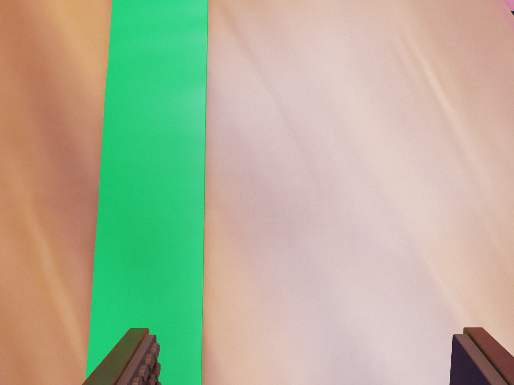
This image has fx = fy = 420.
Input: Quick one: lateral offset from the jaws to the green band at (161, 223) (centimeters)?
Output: Left by 6.2 centimeters
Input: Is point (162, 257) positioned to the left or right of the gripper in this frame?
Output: Left
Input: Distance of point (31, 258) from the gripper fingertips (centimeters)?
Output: 15.0 centimeters
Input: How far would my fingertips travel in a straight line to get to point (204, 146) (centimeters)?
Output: 11.9 centimeters
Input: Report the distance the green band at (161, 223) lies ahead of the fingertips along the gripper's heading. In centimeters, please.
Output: 9.0 centimeters
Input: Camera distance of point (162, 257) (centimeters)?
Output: 19.2 centimeters
